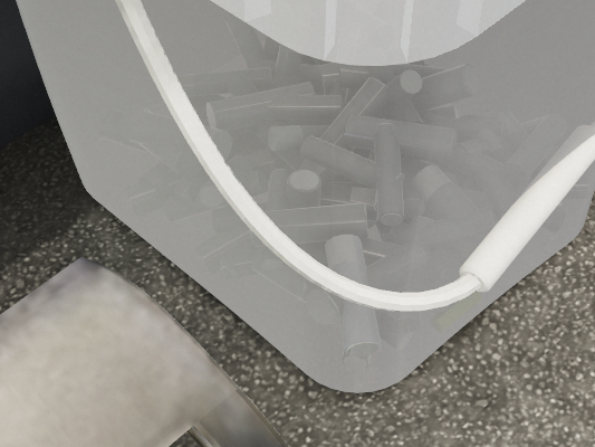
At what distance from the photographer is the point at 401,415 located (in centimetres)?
49.5

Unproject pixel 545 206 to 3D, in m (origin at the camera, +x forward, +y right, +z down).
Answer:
(0.465, 0.089, -0.006)

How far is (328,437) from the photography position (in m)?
0.490

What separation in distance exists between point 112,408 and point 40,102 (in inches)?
10.72

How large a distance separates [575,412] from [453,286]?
0.090m

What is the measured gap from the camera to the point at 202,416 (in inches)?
14.61

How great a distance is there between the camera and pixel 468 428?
490 mm

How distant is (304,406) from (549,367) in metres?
0.098

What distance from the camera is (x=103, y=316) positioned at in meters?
0.370

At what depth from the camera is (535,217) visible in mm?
462

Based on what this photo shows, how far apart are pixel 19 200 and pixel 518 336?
0.227 meters

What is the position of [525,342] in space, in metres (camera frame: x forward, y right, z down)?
(0.516, 0.091, 0.047)

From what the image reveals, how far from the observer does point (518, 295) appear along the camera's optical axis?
53.2cm

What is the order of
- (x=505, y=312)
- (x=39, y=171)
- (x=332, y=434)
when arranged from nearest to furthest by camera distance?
(x=332, y=434) → (x=505, y=312) → (x=39, y=171)

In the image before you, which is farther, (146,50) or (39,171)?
(39,171)

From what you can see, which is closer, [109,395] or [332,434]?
[109,395]

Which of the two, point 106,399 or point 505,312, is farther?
point 505,312

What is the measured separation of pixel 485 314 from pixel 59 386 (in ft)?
0.720

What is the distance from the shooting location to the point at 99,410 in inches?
14.21

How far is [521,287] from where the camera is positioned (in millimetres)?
535

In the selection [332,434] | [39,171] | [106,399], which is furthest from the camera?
[39,171]

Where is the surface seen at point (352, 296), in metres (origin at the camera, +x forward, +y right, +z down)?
(0.419, 0.018, 0.024)

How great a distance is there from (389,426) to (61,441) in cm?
17.0
